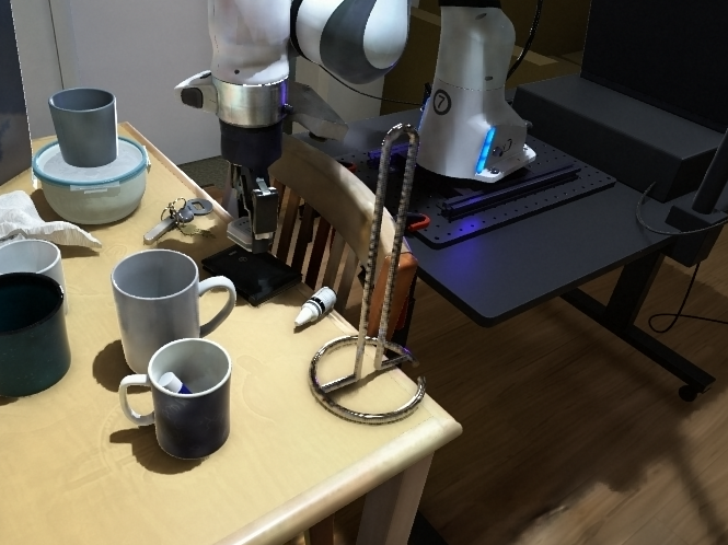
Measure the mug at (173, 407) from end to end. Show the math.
Real size ≈ 11.3 cm
Edge pixels: (172, 456), (176, 340)
Apparent size = √((176 − 172)² + (456 − 340)²) = 116 px
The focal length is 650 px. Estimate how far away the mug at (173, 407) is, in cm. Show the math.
Distance from the camera = focal length × real size ÷ apparent size = 650 × 11.3 ÷ 116 = 63.3 cm
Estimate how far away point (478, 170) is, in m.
1.033
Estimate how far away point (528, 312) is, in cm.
213.7
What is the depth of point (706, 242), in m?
1.064
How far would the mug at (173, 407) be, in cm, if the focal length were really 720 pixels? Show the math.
Distance from the camera = focal length × real size ÷ apparent size = 720 × 11.3 ÷ 116 = 70.1 cm
